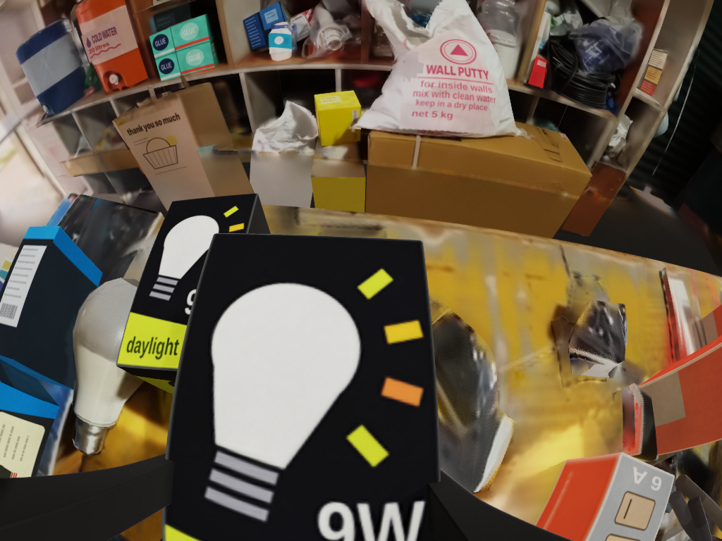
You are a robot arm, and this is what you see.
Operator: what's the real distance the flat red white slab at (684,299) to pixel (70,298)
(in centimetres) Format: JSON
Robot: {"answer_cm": 50.0}
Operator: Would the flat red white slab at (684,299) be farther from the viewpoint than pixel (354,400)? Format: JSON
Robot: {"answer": true}
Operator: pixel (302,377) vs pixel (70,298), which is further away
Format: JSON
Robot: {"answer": "pixel (70,298)"}
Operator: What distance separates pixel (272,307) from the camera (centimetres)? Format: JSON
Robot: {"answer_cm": 7.1}
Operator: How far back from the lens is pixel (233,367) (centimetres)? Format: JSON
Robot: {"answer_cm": 6.3}
